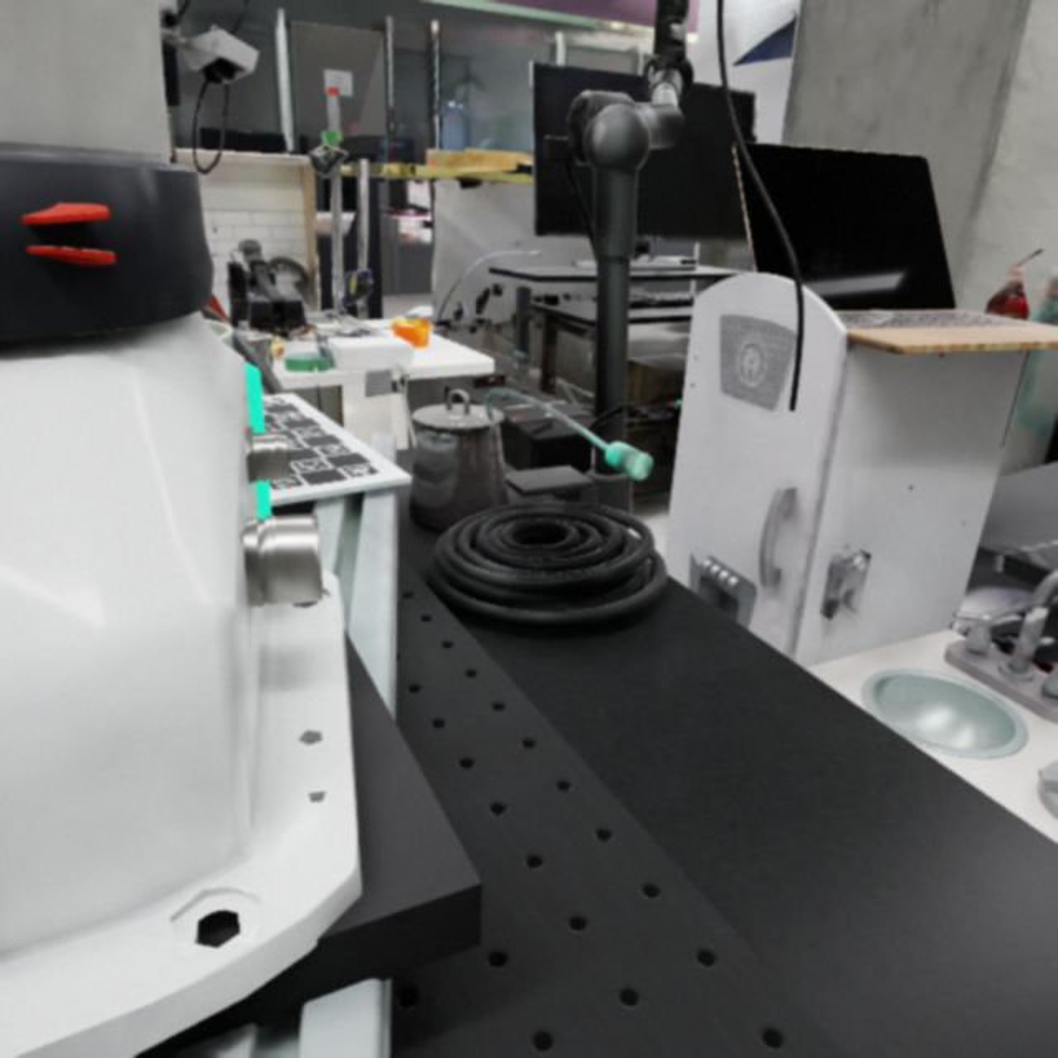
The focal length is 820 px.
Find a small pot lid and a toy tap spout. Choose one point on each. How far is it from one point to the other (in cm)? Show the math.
Small pot lid: pixel (470, 415), depth ≈ 49.2 cm
Toy tap spout: pixel (1022, 655), depth ≈ 92.8 cm
Gap in the image plane ≈ 63.0 cm
Depth gap = 92.8 − 49.2 = 43.6 cm
Total distance = √(gap in the image plane² + depth gap²) = √(63.0² + 43.6²) = 76.6 cm
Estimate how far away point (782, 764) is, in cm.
31.8
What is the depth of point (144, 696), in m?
0.146
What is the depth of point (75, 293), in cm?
16.7
